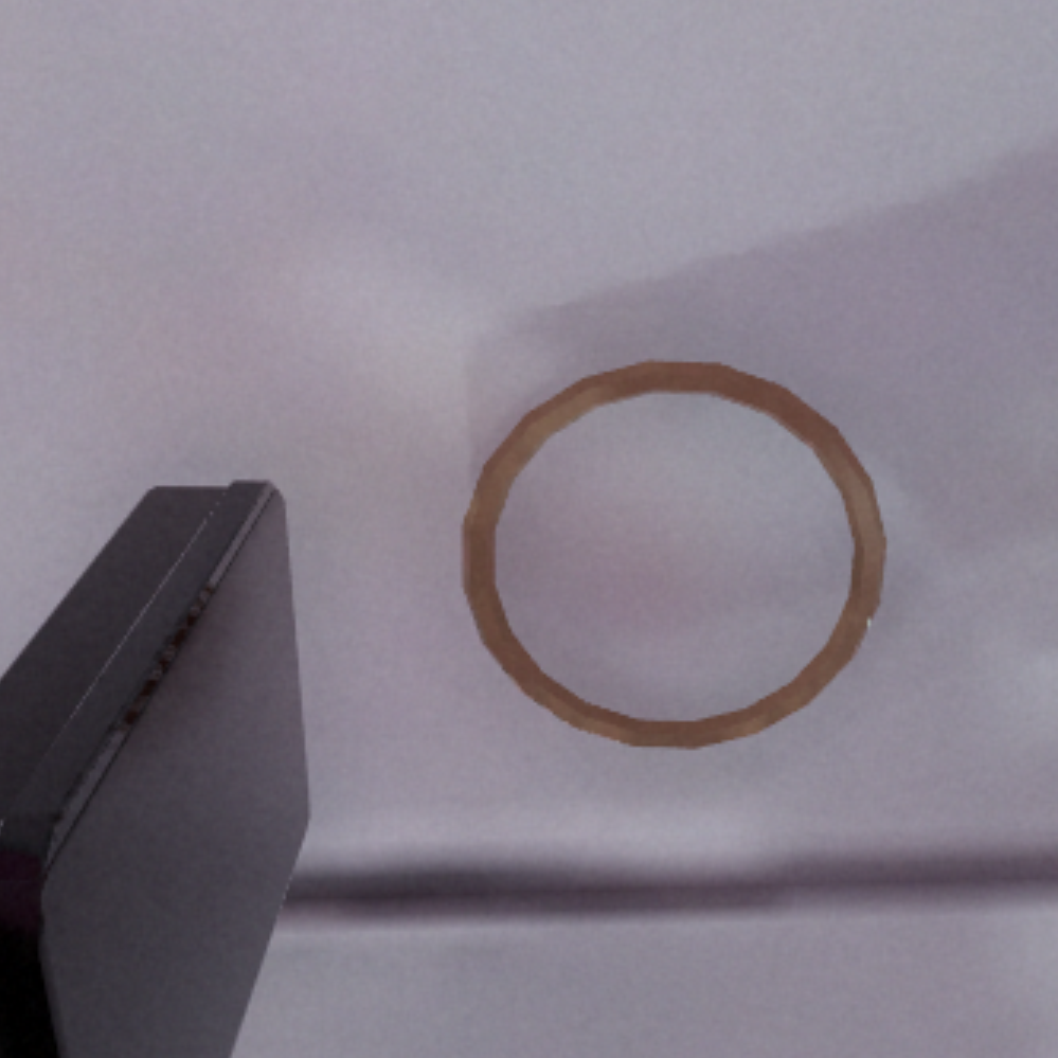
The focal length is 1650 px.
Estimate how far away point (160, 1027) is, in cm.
6.5
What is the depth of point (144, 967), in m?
0.06
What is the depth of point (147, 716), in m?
0.06
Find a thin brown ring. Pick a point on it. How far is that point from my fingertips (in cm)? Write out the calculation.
Where the fingertips would meet: at (722, 634), depth ≈ 9.4 cm
Thin brown ring: at (856, 487), depth ≈ 9.7 cm
Forward = object depth - fingertip depth = 9.7 - 9.4 = 0.3 cm
Right of the fingertips ≈ 0.8 cm
Down from the fingertips ≈ -0.8 cm
Straight-line distance = √(forward² + right² + down²) = √(0.3² + 0.8² + (-0.8)²) = 1.2 cm
